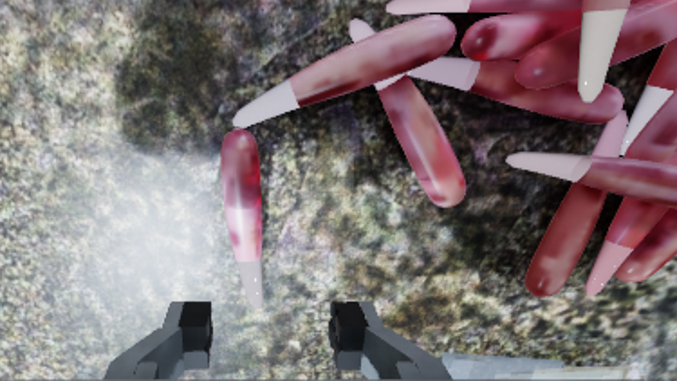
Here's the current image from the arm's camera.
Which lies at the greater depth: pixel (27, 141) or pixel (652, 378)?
pixel (652, 378)

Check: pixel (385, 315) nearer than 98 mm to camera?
no

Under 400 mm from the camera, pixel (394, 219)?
yes

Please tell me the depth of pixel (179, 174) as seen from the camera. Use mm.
190

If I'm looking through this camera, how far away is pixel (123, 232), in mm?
192

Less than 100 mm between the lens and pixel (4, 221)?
no

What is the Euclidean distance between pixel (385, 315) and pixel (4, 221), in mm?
218

